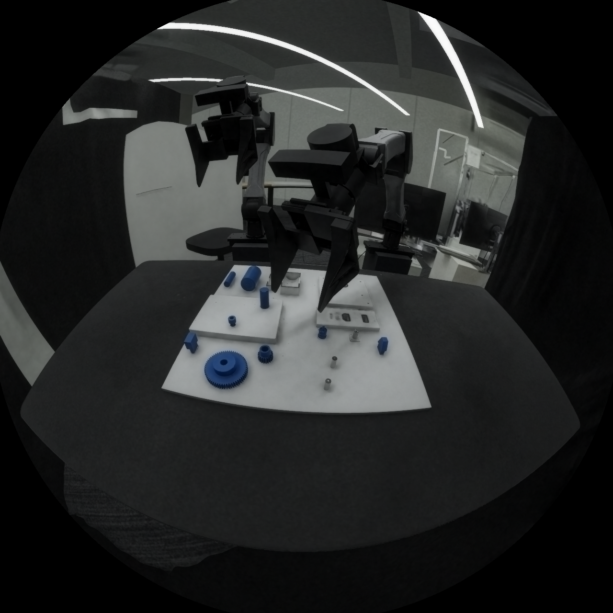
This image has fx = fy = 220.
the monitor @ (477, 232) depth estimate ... 128.3 centimetres
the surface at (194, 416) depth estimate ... 22.7 centimetres
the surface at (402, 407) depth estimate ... 25.5 centimetres
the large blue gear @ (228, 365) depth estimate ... 27.0 centimetres
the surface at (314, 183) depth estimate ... 23.5 centimetres
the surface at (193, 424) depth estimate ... 21.8 centimetres
